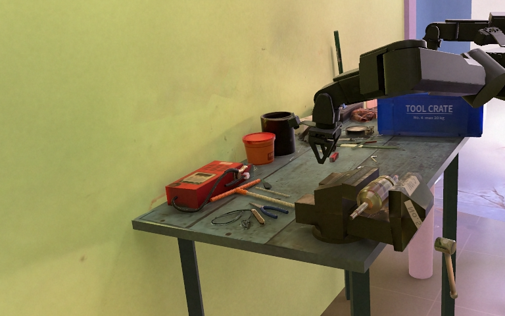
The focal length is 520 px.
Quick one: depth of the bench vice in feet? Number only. 3.9
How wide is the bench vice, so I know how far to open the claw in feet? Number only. 0.6
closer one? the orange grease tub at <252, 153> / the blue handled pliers blue handled pliers
